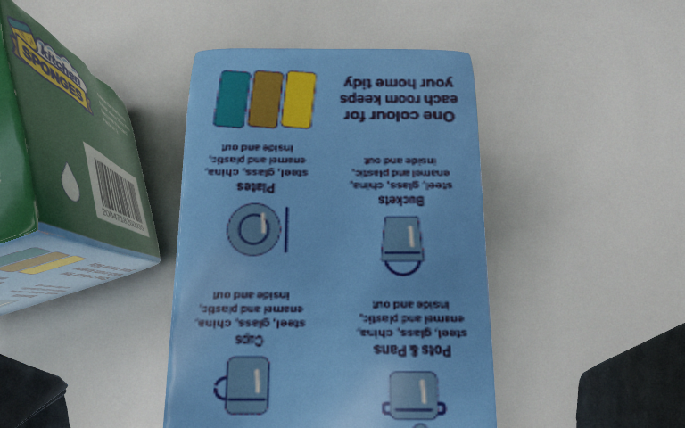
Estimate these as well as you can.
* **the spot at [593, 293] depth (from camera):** 0.16 m
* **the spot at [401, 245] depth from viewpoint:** 0.10 m
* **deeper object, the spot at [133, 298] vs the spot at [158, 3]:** The spot at [158, 3]
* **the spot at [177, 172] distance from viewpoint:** 0.17 m
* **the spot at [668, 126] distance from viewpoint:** 0.18 m
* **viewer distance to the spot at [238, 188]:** 0.10 m
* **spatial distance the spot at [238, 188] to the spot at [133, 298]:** 0.09 m
